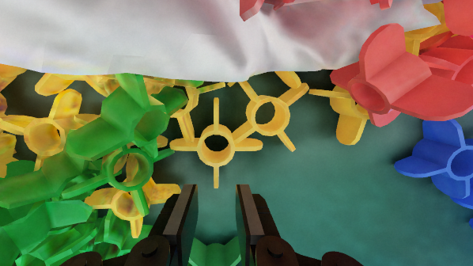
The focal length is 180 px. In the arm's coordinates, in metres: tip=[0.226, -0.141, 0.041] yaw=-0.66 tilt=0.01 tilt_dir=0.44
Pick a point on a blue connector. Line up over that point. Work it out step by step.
Blue connector: at (447, 175)
Going straight down, the gripper lands at: (217, 187)
Offset right in the image ≈ 0.137 m
Offset up in the image ≈ 0.010 m
Image right, in the arm's axes = (cos(yaw), sin(yaw)) = (cos(-0.66), sin(-0.66)) = (0.790, -0.613)
Image up, in the arm's axes = (-sin(yaw), cos(yaw)) = (0.613, 0.790)
Move = offset right × image right + offset up × image up = 0.137 × (0.790, -0.613) + 0.010 × (0.613, 0.790) = (0.114, -0.076) m
New position = tip + move = (0.226, -0.141) + (0.114, -0.076) = (0.340, -0.217) m
Length of the move = √(0.114² + (-0.076)²) = 0.137 m
Already lined up (within 0.02 m)? 0.137 ≥ 0.02, so no
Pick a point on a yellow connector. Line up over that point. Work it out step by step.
Yellow connector: at (223, 160)
Going straight down, the gripper lands at: (217, 187)
Offset right in the image ≈ 0.004 m
Offset up in the image ≈ 0.019 m
Image right, in the arm's axes = (cos(yaw), sin(yaw)) = (cos(-0.66), sin(-0.66)) = (0.790, -0.613)
Image up, in the arm's axes = (-sin(yaw), cos(yaw)) = (0.613, 0.790)
Move = offset right × image right + offset up × image up = 0.004 × (0.790, -0.613) + 0.019 × (0.613, 0.790) = (0.015, 0.013) m
New position = tip + move = (0.226, -0.141) + (0.015, 0.013) = (0.241, -0.128) m
Length of the move = √(0.015² + 0.013²) = 0.01985 m
Already lined up (within 0.02 m)? 0.01985 < 0.02, so yes
